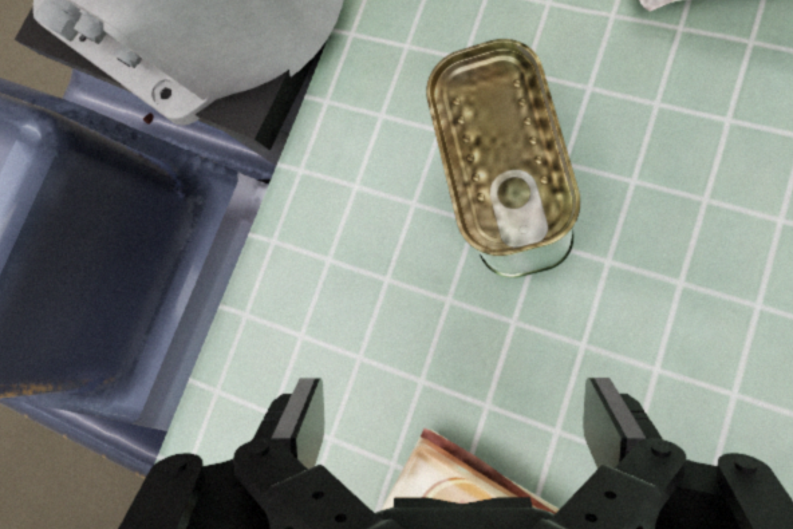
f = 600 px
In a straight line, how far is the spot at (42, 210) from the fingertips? around 34.0cm
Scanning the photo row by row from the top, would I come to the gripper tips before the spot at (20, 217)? no
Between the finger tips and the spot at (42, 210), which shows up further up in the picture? the spot at (42, 210)
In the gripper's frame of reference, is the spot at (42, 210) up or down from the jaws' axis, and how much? up by 2.1cm
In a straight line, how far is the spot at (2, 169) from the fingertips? around 34.9cm
